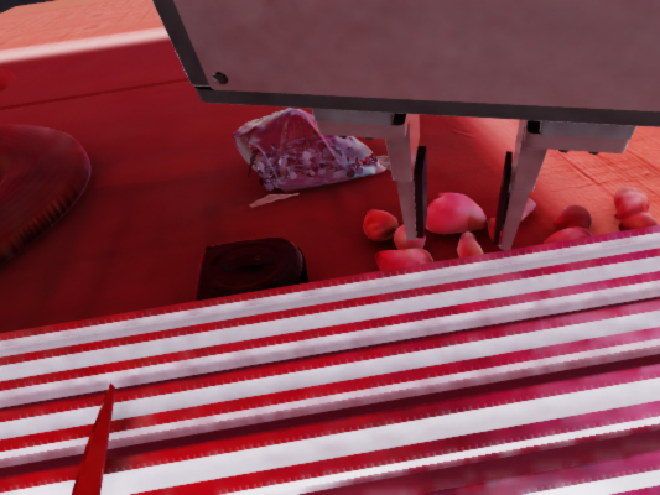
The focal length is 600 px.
1. Which is at less depth: the point at (349, 470) or the garlic clove at (573, 212)?
The point at (349, 470)
2. In this image, is the point at (333, 87) over 76 millimeters away from the camera?
Yes
3. depth of the point at (453, 125) relative to the point at (255, 460), how much more
(Unit: millimeters)
354 millimeters
4. depth from camera for the point at (551, 490)
(Unit: millimeters)
172 millimeters
5. Need depth of the point at (237, 166) from the camera. (Unit: millimeters)
537 millimeters
6. What is the depth value of the point at (244, 415) (millimeters)?
217 millimeters
7. How much is the distance from the point at (333, 87) to the garlic clove at (573, 212) (millimeters)?
266 millimeters
